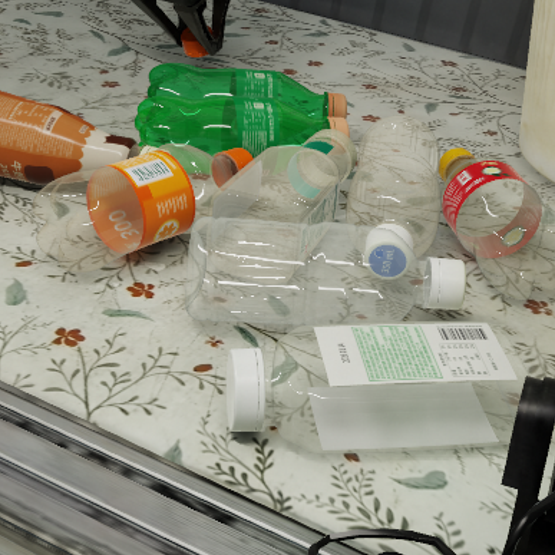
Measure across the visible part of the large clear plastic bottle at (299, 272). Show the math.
Actual size ≈ 14.2 cm
Edge pixels: (186, 268), (431, 278)
Apparent size = √((431 - 186)² + (278 - 268)²) = 245 px
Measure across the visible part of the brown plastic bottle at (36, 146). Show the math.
Actual size ≈ 5.7 cm
Edge pixels: (27, 181), (48, 103)
Apparent size = √((48 - 27)² + (181 - 103)²) = 81 px
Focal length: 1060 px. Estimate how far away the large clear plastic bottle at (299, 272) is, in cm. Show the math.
Depth = focal length · actual size / apparent size = 1060 · 14.2 / 245 = 61.4 cm
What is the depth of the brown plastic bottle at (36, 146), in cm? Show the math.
Depth = focal length · actual size / apparent size = 1060 · 5.7 / 81 = 74.6 cm
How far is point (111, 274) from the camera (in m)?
0.666
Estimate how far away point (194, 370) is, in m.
0.585
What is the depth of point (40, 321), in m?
0.611
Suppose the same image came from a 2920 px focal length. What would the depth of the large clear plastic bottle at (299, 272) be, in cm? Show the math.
Depth = focal length · actual size / apparent size = 2920 · 14.2 / 245 = 169.2 cm
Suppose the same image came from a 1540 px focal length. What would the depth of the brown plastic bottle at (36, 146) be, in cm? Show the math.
Depth = focal length · actual size / apparent size = 1540 · 5.7 / 81 = 108.4 cm
